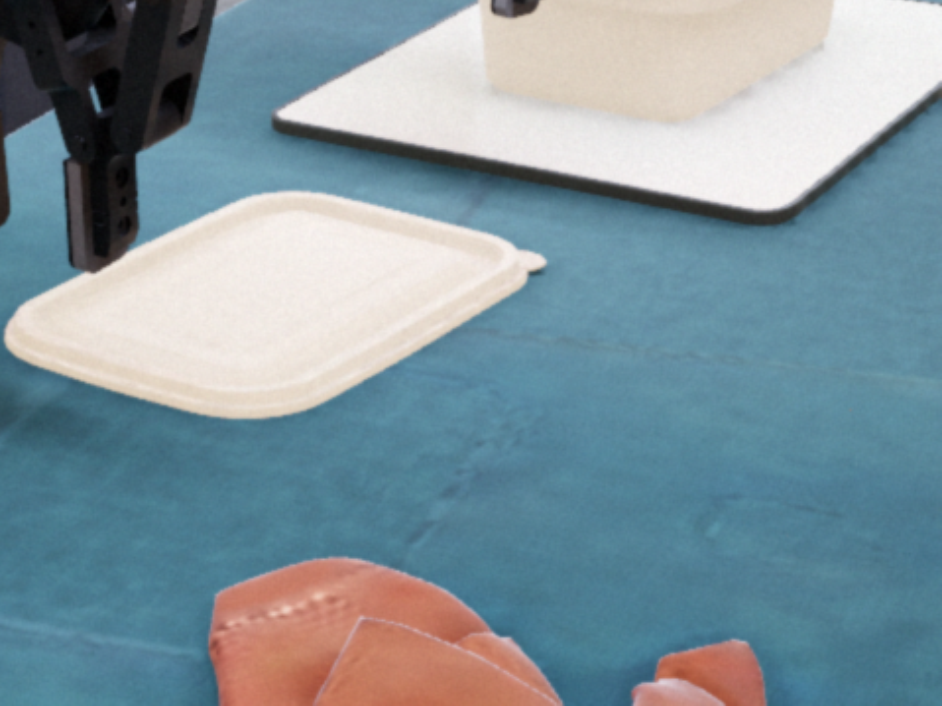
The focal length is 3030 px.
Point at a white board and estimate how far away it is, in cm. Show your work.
Position in the image: (775, 177)
Edges: (271, 124), (933, 102)
Span in pixels = √((933 - 271)² + (124 - 102)²) = 662 px
Actual span ≈ 27.1 cm
Depth = focal length · actual span / span in pixels = 3030 · 27.1 / 662 = 124.0 cm
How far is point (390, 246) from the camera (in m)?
1.09
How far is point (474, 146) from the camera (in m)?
1.19
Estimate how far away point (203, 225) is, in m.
1.11
